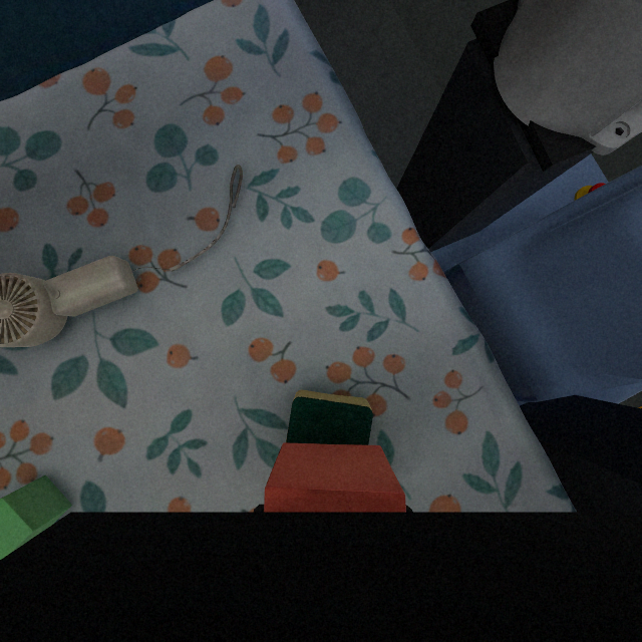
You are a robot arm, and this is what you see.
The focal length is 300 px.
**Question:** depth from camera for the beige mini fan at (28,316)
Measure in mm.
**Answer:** 251 millimeters

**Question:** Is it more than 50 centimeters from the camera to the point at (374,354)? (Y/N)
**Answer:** N

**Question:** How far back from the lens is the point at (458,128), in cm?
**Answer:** 36.7 centimeters

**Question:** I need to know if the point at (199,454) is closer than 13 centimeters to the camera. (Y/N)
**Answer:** N

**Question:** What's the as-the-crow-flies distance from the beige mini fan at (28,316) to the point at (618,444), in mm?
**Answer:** 673 millimeters

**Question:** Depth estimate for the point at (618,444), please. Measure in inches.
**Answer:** 15.3 inches

